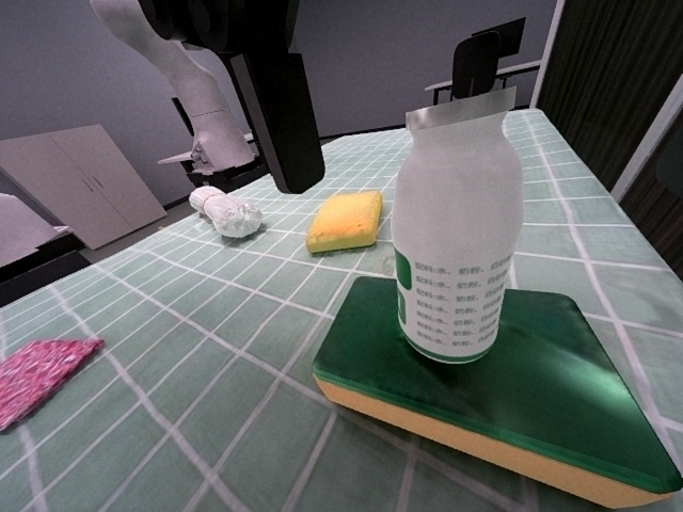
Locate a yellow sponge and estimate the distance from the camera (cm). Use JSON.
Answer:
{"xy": [329, 232], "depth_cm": 20.6}

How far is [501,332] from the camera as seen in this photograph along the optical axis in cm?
8.7

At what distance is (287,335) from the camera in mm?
147

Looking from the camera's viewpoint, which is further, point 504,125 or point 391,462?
point 504,125

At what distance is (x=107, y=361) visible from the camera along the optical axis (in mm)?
163

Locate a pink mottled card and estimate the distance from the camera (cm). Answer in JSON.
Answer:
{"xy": [33, 376], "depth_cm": 15.9}

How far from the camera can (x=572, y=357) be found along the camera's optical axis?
74mm

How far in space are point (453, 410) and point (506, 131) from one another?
0.54 metres

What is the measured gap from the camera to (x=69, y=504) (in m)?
0.10

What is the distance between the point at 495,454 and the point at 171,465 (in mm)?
140

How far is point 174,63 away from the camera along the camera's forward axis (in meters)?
0.50

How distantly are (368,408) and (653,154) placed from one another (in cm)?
71.3

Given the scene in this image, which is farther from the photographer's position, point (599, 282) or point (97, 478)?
point (599, 282)

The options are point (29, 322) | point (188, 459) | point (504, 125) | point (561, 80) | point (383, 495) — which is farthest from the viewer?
point (561, 80)

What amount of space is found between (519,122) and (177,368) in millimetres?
669

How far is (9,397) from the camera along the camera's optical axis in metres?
0.15

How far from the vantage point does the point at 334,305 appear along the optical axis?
159mm

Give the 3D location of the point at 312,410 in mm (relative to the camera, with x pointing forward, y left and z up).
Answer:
(108, 15, -78)

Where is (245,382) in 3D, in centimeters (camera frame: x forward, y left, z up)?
(12.6, 5.6, -7.5)
